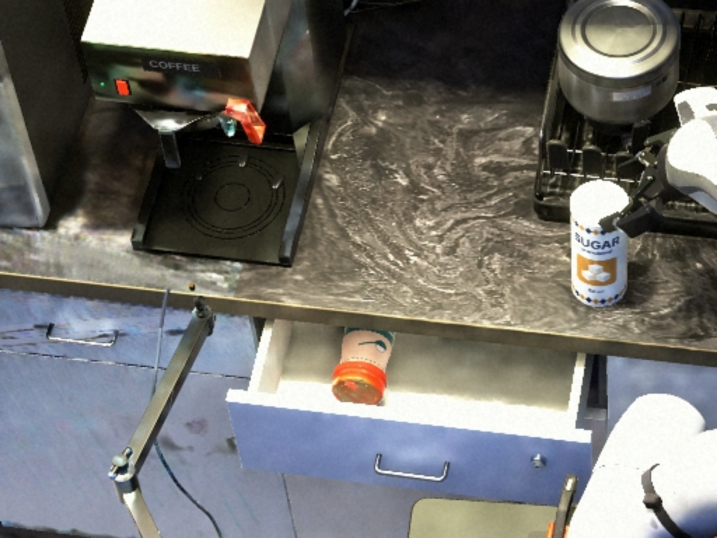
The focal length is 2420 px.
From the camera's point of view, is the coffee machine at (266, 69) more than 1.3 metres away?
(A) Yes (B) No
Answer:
A
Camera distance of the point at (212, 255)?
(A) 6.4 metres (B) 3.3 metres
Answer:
B
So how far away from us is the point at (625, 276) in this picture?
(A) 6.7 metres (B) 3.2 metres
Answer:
B
